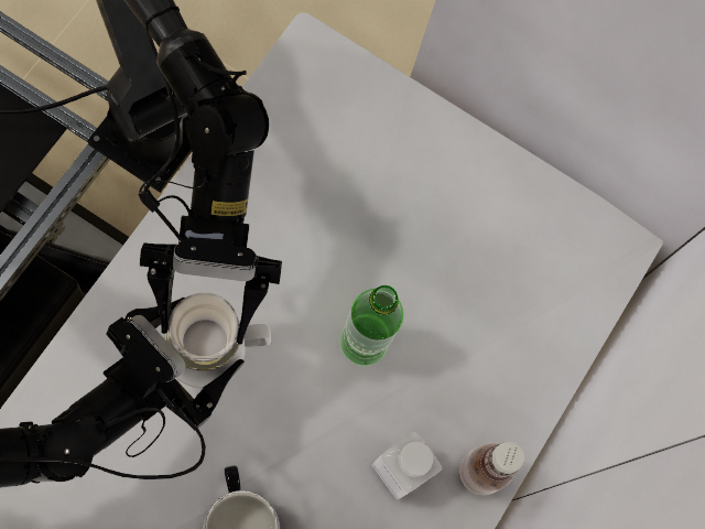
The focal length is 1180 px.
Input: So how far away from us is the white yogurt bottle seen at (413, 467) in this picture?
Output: 4.4ft.
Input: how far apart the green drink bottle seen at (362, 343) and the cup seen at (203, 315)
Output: 0.6ft.
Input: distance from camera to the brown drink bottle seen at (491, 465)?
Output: 4.4ft.
